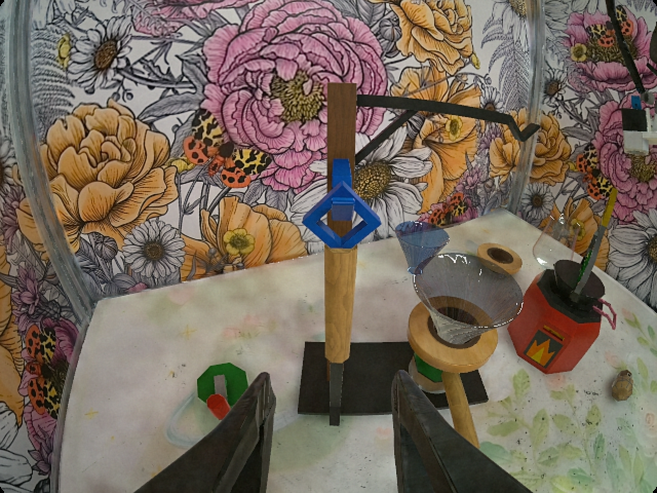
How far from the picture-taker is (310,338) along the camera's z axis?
37.0cm

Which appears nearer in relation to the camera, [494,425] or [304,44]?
[494,425]

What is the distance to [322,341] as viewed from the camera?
14.39 inches

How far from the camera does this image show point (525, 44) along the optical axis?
52.0 cm

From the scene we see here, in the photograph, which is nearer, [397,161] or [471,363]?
[471,363]

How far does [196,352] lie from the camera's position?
1.106 feet

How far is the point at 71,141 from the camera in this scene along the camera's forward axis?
299 millimetres

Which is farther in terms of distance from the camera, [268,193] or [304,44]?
[268,193]

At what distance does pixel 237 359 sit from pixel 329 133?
0.301 metres

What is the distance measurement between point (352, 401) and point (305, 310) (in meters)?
0.169

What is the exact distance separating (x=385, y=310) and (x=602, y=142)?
2.436 ft

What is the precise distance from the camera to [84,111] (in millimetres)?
289

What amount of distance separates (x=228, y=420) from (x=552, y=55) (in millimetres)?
1003

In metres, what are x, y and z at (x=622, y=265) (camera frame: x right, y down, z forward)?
(0.793, 0.051, 0.455)

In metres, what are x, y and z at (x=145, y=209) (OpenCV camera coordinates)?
(-0.321, -0.066, 0.417)

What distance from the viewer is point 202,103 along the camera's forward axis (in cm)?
37.3

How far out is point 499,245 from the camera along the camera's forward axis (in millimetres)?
524

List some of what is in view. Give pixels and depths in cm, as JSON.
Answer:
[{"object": "stove", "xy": [558, 326], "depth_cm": 25.8}, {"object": "stand", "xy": [345, 119], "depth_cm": 16.0}, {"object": "clear glass carafe", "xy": [559, 248], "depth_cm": 45.7}, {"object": "blue dripper", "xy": [415, 248], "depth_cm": 43.1}, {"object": "grey ribbed glass dripper", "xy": [464, 309], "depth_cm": 27.4}]
